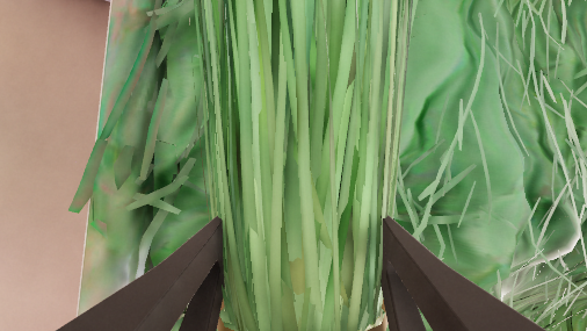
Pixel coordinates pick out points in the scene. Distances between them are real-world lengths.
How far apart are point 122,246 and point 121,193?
0.086ft

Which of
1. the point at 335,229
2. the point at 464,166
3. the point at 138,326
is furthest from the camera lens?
the point at 464,166

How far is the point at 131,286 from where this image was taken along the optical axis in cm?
6.9

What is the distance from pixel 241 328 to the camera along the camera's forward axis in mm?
103

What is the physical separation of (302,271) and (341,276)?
13mm

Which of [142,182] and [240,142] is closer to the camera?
[240,142]

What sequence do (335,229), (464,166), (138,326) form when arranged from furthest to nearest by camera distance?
(464,166)
(335,229)
(138,326)

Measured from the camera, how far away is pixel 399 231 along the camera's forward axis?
94 mm

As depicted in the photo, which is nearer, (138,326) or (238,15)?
(138,326)

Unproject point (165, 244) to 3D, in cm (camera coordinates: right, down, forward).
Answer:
(-6.9, 4.2, 17.8)

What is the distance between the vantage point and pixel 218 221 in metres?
0.104

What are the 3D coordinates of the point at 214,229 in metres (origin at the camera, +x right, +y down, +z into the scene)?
(-0.023, 0.019, 0.097)

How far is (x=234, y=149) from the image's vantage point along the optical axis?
0.339ft

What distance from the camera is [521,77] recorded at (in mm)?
170

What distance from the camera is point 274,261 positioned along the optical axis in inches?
3.72

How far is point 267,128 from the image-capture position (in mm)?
96

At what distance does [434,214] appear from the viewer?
16.6cm

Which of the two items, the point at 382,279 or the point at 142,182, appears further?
the point at 142,182

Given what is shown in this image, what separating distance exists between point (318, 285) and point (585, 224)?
0.576ft

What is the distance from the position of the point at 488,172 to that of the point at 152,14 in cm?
18.3

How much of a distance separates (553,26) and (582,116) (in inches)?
2.24

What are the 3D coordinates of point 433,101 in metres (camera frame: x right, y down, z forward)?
(0.072, -0.033, 0.162)

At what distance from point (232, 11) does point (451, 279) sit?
97 mm
